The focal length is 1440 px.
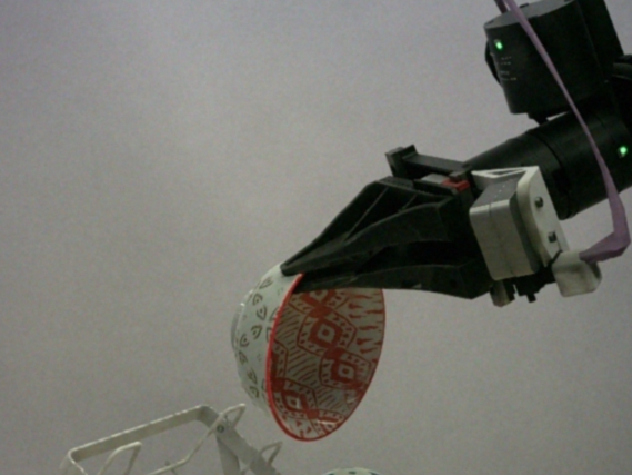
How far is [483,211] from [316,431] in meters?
0.223

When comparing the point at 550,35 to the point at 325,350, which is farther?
the point at 325,350

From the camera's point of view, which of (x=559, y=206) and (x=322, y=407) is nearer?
(x=559, y=206)

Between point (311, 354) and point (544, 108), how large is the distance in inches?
8.78

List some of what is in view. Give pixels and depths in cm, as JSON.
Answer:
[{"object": "patterned bowl", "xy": [339, 348], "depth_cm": 92.2}, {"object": "white wire dish rack", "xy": [257, 462], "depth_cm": 100.1}]

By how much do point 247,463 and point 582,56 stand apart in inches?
14.90

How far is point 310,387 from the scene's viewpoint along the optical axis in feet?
2.994

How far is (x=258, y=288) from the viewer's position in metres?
0.851

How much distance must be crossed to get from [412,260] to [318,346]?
0.134 metres

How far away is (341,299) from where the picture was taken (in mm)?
915

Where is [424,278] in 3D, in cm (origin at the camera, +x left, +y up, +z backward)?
(-6.1, -2.3, -80.4)

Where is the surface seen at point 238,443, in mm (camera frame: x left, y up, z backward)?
(54, -144, -1008)

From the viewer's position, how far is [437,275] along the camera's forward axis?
796 mm

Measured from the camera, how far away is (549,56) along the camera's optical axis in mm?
810

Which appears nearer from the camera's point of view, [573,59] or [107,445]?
[573,59]

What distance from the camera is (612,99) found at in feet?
2.744

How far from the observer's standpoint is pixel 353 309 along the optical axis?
0.915 meters

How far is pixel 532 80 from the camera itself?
817 millimetres
